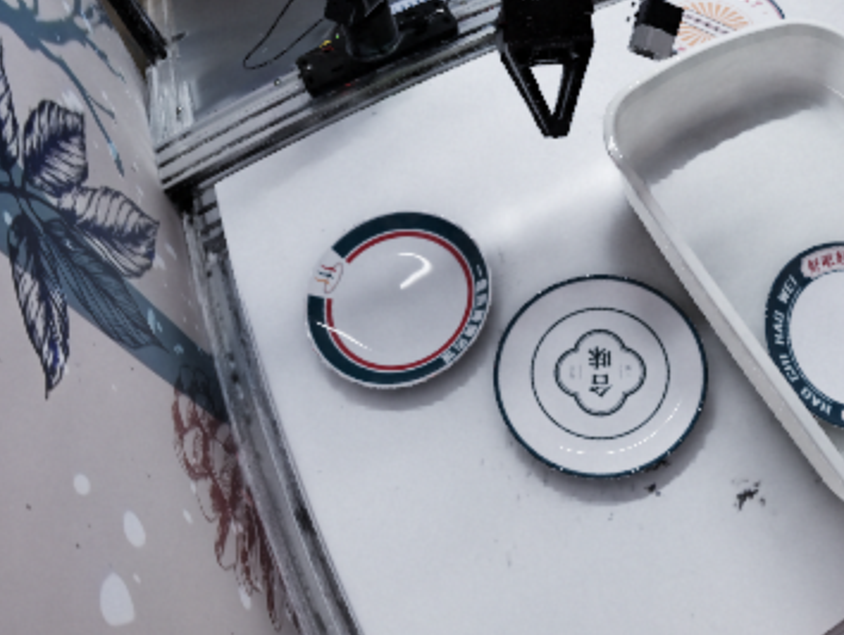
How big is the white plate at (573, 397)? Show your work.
Actual size: about 17.8 cm
Opposite edges: (493, 377), (707, 377)
Size in pixels = 707 - 493 = 214 px
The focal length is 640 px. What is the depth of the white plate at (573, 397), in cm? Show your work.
Distance = focal length * actual size / size in pixels = 640 * 17.8 / 214 = 53.2 cm
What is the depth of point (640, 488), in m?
0.48
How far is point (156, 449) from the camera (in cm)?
40.5
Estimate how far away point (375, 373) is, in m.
0.55
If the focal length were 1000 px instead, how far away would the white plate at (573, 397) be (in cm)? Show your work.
Distance = focal length * actual size / size in pixels = 1000 * 17.8 / 214 = 83.2 cm
